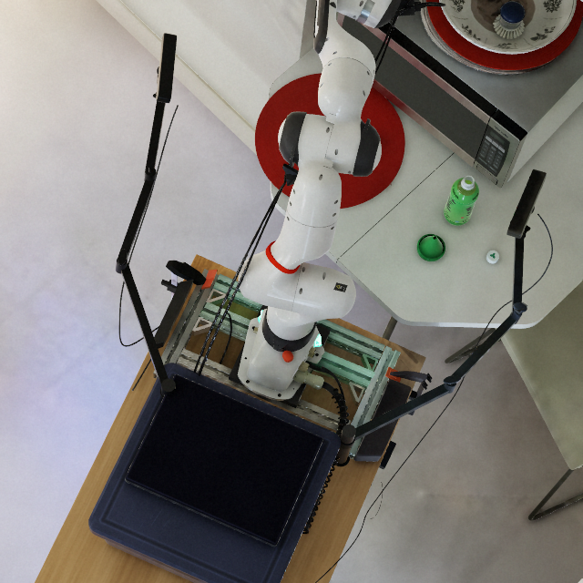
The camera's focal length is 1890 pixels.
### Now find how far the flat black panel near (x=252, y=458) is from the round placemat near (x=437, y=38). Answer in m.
1.1

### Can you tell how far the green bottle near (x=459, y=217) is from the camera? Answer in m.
4.6

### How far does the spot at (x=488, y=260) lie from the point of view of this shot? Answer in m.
4.6

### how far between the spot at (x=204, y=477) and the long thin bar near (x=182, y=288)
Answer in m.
0.5

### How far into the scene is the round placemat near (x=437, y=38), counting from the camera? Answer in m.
4.5

